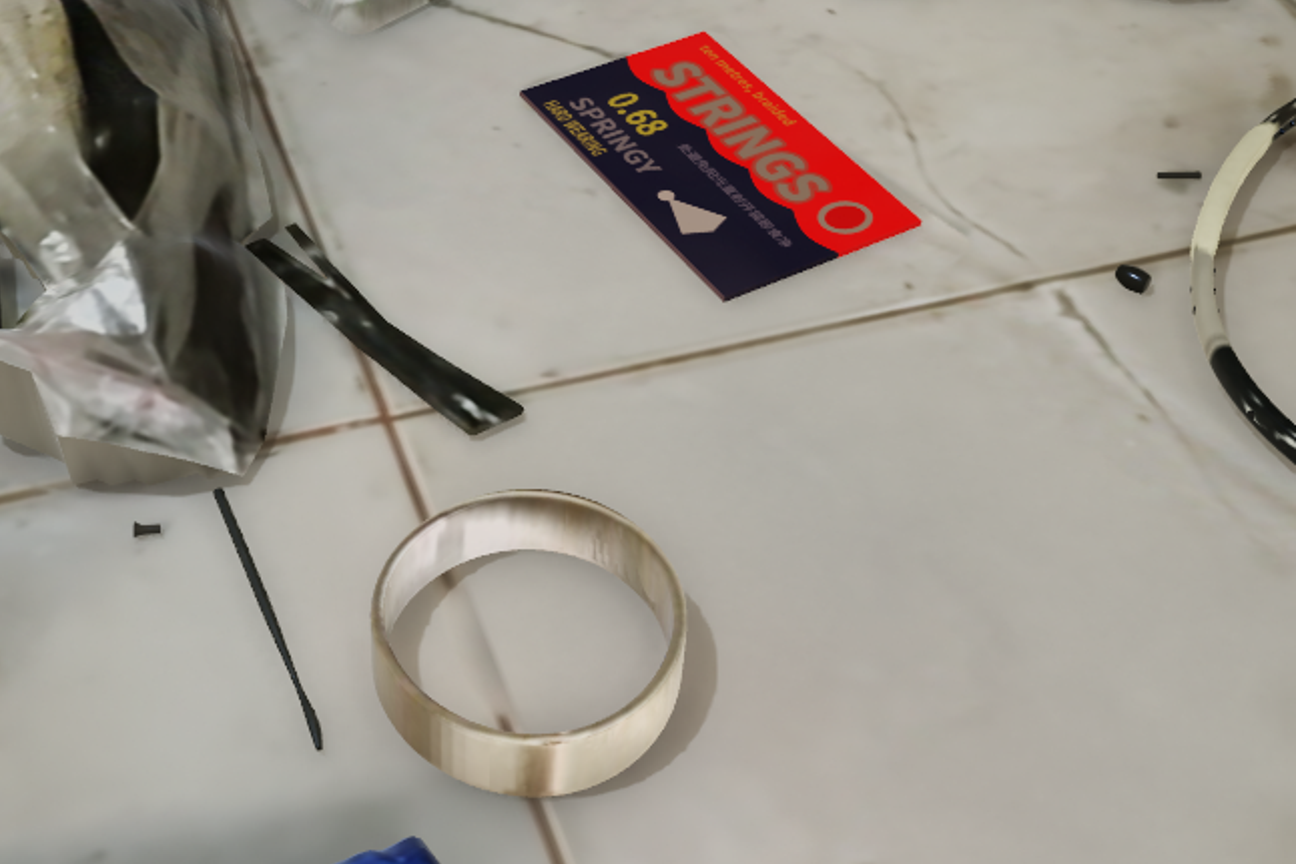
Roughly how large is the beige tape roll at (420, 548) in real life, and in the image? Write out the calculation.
Physical span ~ 8.0 cm
Edge pixels: (371, 643), (684, 643)
Span in the image = 684 - 371 = 313 px
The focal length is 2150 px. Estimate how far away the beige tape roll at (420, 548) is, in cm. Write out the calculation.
Distance = focal length * physical span / span in the image = 2150 * 8.0 / 313 = 55.0 cm
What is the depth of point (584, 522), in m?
0.59
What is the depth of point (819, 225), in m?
0.72
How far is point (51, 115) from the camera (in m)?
0.71
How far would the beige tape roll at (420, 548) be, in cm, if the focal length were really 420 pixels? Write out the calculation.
Distance = focal length * physical span / span in the image = 420 * 8.0 / 313 = 10.7 cm
